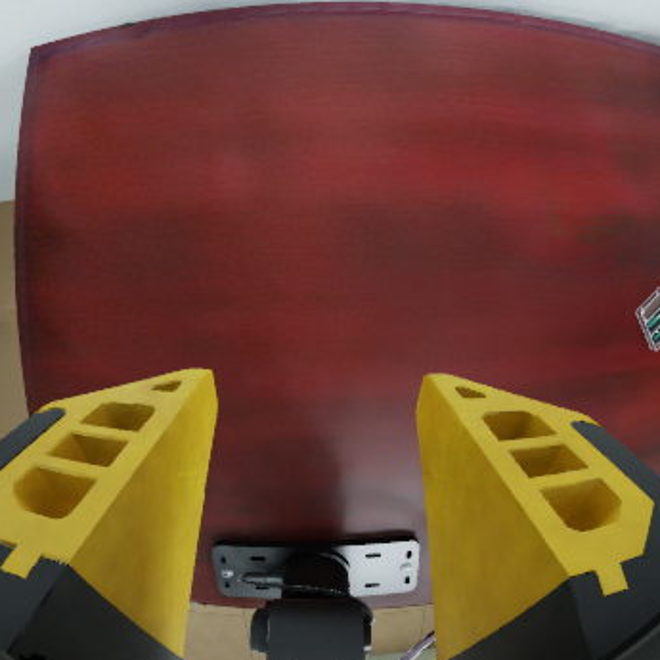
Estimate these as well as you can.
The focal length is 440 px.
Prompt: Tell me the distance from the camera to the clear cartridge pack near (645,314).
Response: 14.6 in.

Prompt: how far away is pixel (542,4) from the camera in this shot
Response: 12.7 in.

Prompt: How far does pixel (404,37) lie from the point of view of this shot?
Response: 13.0 in.

